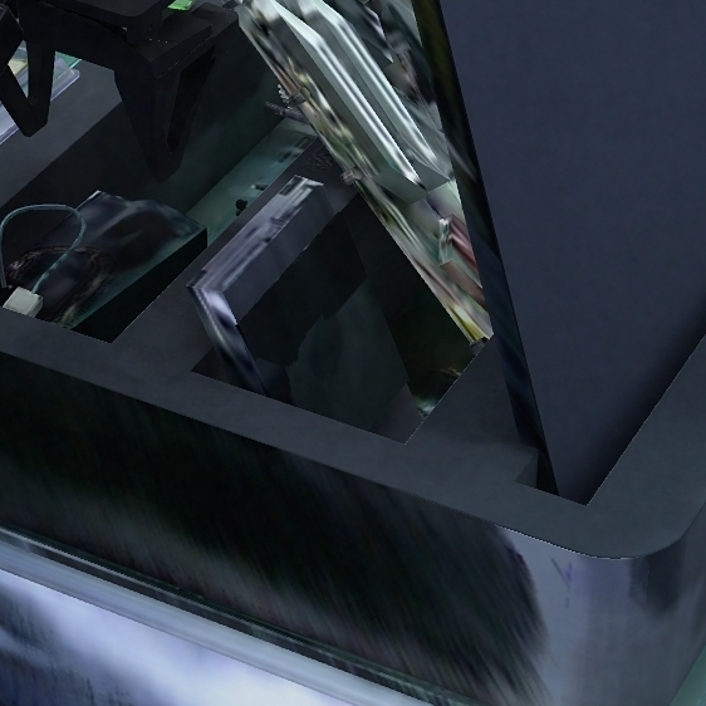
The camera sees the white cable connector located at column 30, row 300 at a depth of 43.2 inches.
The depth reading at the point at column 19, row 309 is 43.1 inches.
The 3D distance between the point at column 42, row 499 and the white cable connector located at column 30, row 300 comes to 3.4 inches.
